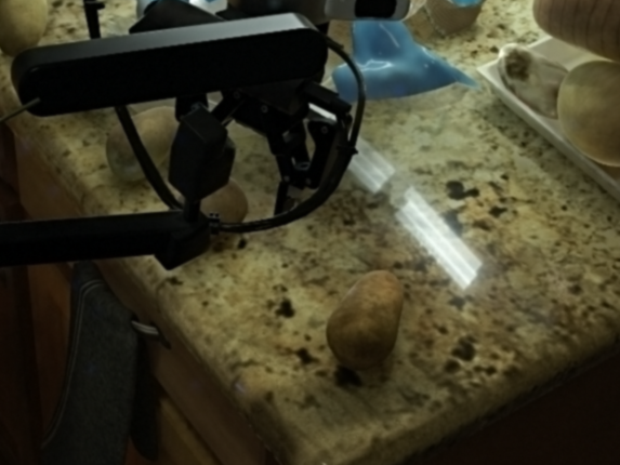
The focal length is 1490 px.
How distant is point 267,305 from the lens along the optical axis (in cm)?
116.8

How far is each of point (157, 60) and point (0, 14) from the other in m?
0.575

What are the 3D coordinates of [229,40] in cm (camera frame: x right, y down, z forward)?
(-4.4, -10.4, 80.9)

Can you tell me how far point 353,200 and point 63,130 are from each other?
0.858 feet

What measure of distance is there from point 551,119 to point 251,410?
1.366 feet

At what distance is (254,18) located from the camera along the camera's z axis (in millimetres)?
836

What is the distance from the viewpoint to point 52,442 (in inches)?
58.17

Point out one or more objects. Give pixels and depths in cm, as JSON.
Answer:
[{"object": "hanging grey towel", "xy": [103, 420], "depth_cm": 135.2}]

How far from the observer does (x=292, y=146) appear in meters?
1.107

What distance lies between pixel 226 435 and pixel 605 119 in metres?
0.410

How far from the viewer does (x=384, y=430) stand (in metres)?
1.091

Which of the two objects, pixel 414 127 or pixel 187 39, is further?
pixel 414 127

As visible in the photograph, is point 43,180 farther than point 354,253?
Yes

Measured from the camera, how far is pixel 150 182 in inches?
40.03

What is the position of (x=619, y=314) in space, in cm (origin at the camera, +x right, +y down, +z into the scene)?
(24.4, 6.4, 118.7)

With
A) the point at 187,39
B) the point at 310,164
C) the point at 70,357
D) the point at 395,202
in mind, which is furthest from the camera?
the point at 70,357

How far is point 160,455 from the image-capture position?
4.742 feet

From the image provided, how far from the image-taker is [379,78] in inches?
48.66
